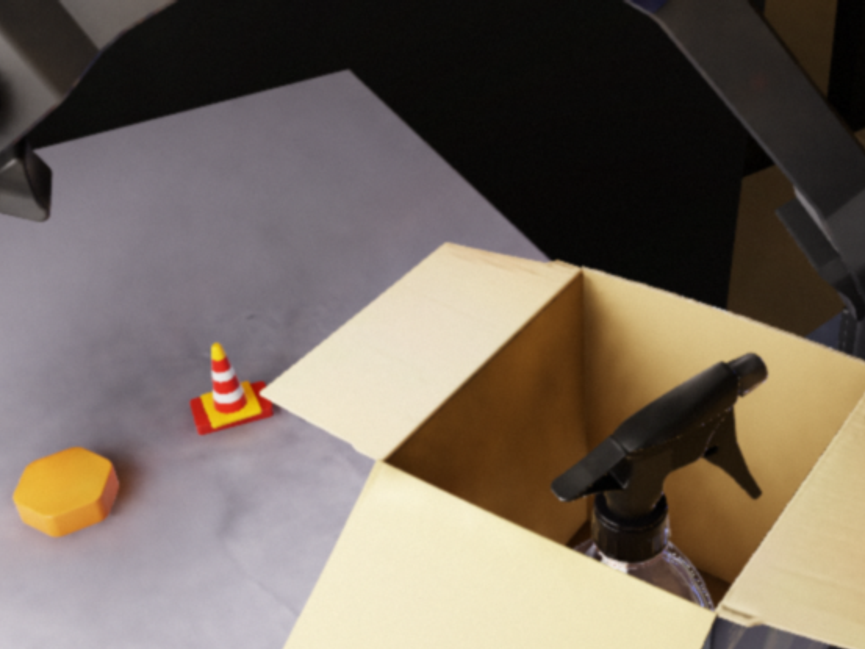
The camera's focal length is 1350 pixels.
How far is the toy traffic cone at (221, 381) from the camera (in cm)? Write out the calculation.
Real size ≈ 4.1 cm
Edge pixels: (211, 354), (237, 420)
Apparent size = √((237 - 211)² + (420 - 354)²) = 71 px
Depth = focal length × real size / apparent size = 1350 × 4.1 / 71 = 78.0 cm
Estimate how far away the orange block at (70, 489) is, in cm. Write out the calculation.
Real size ≈ 5.1 cm
Edge pixels: (17, 509), (115, 474)
Apparent size = √((115 - 17)² + (509 - 474)²) = 104 px
Depth = focal length × real size / apparent size = 1350 × 5.1 / 104 = 66.2 cm
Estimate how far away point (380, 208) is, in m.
0.92
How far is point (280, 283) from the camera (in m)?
0.85
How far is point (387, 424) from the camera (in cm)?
51.3
